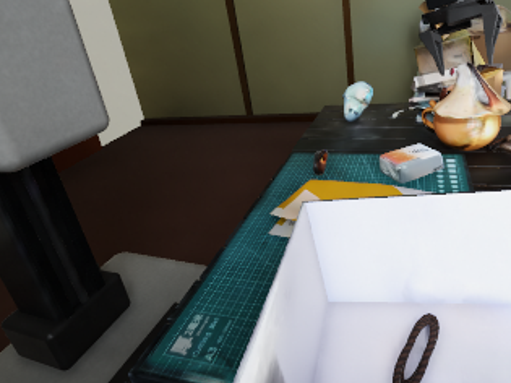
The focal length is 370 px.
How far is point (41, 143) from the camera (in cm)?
45.9
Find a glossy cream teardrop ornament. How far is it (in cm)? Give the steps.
Pixel: (471, 86)
Edges: (452, 118), (488, 84)
Apparent size = sqrt((488 - 452)**2 + (118 - 84)**2) = 50 px
Real size ~ 7.4 cm
Distance from the camera = focal length * real size / apparent size = 370 * 7.4 / 50 = 54.8 cm
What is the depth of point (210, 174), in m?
1.756
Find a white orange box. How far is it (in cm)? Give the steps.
Pixel: (419, 163)
Edges: (382, 172), (439, 153)
Apparent size = sqrt((439 - 382)**2 + (172 - 153)**2) = 60 px
Real size ~ 8.7 cm
Distance from the camera = focal length * real size / apparent size = 370 * 8.7 / 60 = 53.6 cm
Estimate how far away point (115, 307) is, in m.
0.718
